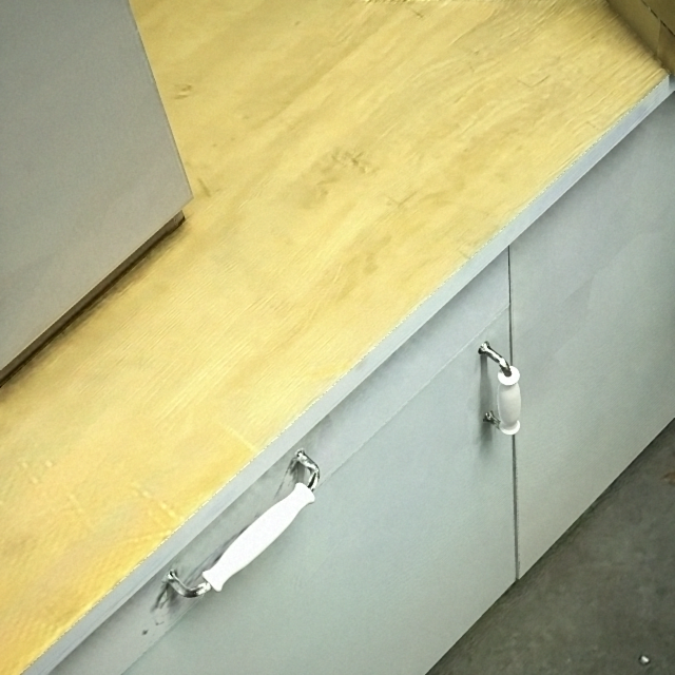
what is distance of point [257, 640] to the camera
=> Around 46.8 inches.
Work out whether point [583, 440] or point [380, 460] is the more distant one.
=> Point [583, 440].
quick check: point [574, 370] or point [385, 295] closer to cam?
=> Point [385, 295].
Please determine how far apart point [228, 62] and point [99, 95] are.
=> Around 11.2 inches.
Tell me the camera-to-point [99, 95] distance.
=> Around 33.9 inches.
